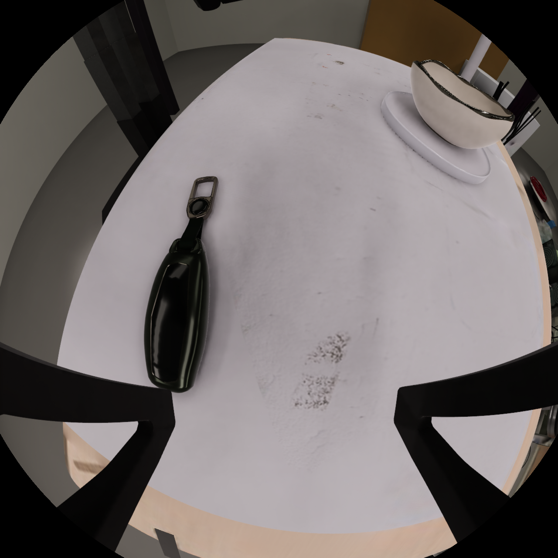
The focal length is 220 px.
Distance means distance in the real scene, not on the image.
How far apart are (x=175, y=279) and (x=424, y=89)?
28.3 cm

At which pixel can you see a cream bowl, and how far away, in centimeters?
[453,109], 11.6 centimeters

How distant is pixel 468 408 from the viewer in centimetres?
2.9

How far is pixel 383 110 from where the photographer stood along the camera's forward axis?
0.192m

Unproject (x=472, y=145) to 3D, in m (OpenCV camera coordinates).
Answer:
(0.211, -0.145, 0.140)

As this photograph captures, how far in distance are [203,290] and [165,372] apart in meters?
0.054

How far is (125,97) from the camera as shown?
0.341 metres

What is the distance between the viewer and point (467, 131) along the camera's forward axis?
0.125m

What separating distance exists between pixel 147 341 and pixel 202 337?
3.6 cm

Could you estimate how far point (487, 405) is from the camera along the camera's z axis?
24 mm

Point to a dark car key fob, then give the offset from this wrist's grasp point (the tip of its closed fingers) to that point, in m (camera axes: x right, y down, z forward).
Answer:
(164, 334), offset (-0.068, -0.012, 0.051)

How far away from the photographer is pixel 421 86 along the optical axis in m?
0.128

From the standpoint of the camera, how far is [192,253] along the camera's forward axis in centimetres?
12.9

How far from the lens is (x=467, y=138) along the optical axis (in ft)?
0.436

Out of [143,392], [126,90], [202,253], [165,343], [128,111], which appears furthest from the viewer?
[128,111]

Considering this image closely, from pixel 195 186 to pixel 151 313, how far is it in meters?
0.102

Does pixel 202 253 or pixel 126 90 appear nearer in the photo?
pixel 202 253

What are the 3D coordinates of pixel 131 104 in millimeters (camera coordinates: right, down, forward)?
(-411, -486, 374)

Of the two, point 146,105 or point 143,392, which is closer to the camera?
point 143,392
